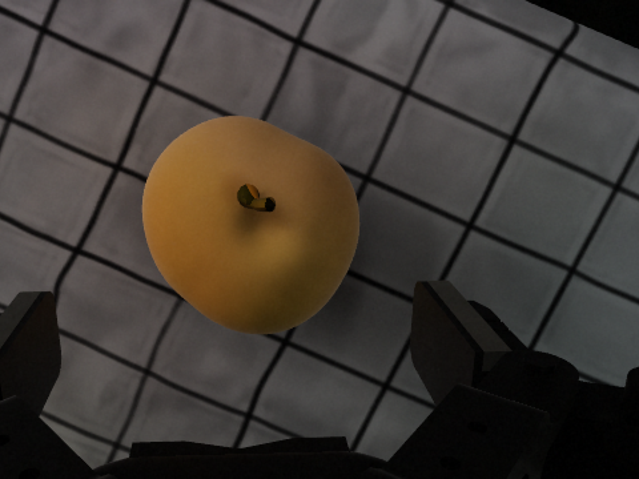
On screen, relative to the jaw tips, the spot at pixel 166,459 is lower.
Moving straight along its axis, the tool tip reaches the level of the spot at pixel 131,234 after 0.108 metres.
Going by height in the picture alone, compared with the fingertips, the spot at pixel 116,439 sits lower.
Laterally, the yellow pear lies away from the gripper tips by 0.003 metres to the left.
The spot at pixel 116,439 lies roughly 0.148 metres from the fingertips.
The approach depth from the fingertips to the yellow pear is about 0.039 metres.
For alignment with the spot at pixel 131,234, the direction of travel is left.
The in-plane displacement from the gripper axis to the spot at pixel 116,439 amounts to 0.051 metres to the left and 0.104 metres down.
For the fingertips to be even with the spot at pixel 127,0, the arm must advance 0.126 metres.
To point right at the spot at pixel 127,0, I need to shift 0.042 metres to the left and 0.079 metres up.
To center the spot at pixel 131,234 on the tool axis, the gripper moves 0.042 metres to the left and 0.015 metres down.
